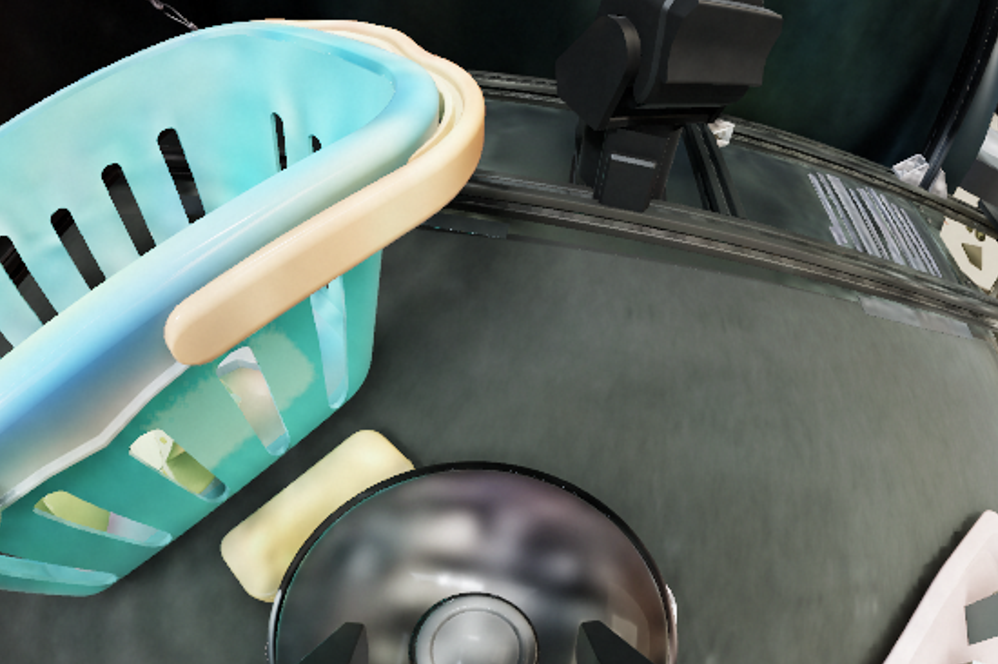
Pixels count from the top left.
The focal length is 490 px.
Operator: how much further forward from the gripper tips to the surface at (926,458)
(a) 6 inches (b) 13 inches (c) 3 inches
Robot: (c)
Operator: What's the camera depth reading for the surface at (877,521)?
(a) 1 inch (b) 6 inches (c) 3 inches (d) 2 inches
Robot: (b)
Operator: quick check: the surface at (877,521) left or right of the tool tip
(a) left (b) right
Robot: (b)
